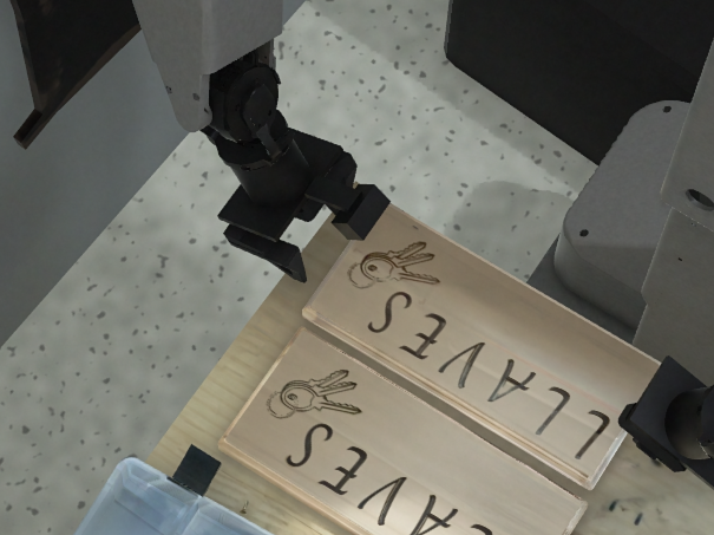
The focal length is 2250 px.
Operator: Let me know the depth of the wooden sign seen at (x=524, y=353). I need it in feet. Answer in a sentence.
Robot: It's 6.4 ft away.
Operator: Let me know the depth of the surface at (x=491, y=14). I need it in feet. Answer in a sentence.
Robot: It's 9.1 ft away.
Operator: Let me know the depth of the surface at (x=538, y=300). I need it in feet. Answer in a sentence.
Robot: It's 6.5 ft away.
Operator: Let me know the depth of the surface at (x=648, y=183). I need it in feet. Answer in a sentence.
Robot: It's 8.1 ft away.
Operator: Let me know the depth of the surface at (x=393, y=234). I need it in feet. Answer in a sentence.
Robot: It's 6.5 ft away.
